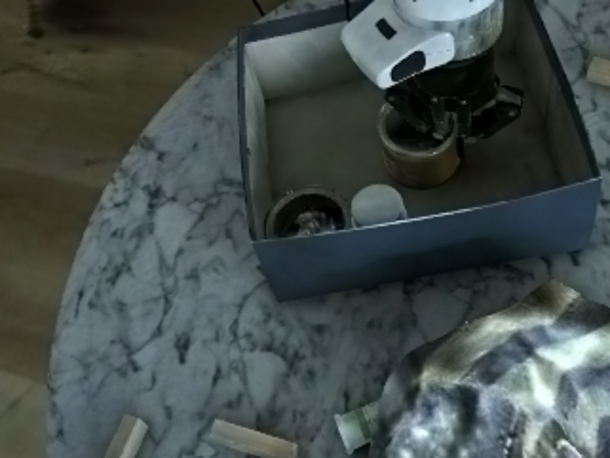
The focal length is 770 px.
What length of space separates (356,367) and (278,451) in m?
0.104

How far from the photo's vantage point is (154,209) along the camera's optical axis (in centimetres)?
85.2

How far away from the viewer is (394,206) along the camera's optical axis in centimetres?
68.1

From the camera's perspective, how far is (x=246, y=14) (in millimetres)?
2084

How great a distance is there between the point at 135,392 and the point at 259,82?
1.185 ft

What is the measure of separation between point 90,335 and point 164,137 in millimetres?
246

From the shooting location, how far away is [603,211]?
0.745m

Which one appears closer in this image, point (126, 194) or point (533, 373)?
point (533, 373)

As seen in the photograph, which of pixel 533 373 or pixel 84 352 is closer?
pixel 533 373

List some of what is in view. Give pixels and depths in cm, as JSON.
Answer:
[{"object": "striped cloth", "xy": [538, 438], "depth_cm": 59.8}]

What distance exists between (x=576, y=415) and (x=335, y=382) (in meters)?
0.212

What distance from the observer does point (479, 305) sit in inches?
28.40

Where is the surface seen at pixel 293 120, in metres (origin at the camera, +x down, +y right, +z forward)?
(-0.124, -0.013, 0.877)

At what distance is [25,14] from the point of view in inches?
88.68

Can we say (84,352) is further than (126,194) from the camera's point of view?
No

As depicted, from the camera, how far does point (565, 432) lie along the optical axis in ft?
2.003

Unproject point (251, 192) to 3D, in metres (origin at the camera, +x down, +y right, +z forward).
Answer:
(-0.034, -0.049, 0.727)

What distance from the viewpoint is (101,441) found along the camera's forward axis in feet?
2.384
